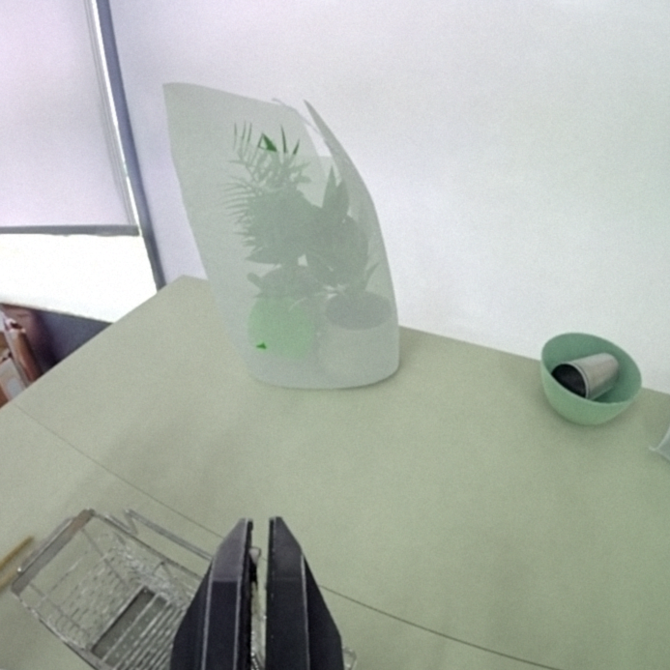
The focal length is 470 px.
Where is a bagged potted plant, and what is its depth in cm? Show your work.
Location: (267, 276)
Endpoints: (198, 250), (375, 207)
Span in pixels = √((375 − 198)² + (250 − 207)²) = 182 px
True span ≈ 18.2 cm
Depth = focal length × true span ÷ span in pixels = 470 × 18.2 ÷ 182 = 47.0 cm
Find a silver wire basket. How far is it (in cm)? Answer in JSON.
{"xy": [116, 652], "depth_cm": 30.4}
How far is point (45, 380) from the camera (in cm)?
64.7
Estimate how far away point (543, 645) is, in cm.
28.3
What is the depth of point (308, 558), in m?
0.393
